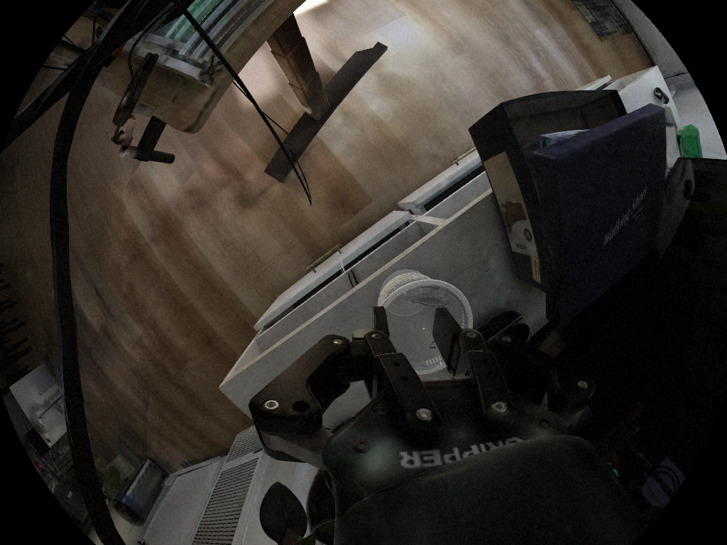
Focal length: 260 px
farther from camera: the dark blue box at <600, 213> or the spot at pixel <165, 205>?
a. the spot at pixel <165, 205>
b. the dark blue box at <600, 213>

a

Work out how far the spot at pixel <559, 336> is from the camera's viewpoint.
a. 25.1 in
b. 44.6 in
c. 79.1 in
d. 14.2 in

d

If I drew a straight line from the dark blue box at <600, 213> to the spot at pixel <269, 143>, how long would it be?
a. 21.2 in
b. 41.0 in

b

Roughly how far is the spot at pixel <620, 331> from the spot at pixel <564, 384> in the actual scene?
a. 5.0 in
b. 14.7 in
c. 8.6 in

b

